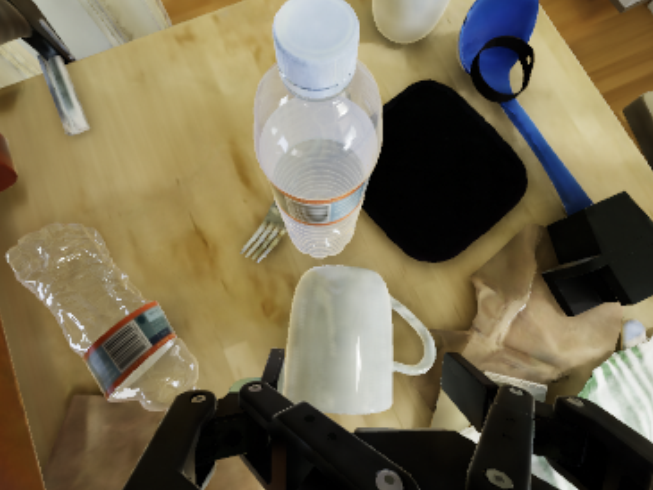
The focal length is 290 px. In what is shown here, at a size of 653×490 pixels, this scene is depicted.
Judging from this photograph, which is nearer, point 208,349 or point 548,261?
point 208,349

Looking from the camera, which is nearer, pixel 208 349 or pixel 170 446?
pixel 170 446

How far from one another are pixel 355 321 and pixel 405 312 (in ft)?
0.203

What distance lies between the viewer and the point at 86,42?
140.9 centimetres

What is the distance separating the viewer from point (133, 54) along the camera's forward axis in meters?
0.344

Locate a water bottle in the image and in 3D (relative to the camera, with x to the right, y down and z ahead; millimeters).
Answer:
(303, 142), at (-9, -39, 119)

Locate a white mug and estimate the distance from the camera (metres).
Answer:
(321, 333), 0.188 metres

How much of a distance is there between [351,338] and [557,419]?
10.9 centimetres

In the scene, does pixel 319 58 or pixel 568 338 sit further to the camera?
pixel 568 338

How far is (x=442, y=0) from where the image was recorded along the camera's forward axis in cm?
30.2

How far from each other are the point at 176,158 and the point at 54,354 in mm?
220

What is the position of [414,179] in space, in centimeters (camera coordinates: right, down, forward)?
(8.6, -5.9, 29.3)

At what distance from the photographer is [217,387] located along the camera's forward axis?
248 mm

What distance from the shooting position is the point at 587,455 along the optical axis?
10.0 cm

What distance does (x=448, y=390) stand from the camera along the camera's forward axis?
0.142 metres

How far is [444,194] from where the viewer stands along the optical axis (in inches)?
11.44

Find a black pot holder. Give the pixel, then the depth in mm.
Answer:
[423, 170], 298 mm

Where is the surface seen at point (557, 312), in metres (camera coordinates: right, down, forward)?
(0.215, 0.067, 0.267)

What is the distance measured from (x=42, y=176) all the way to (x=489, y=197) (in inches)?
17.79

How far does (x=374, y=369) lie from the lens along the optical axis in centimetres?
18.4
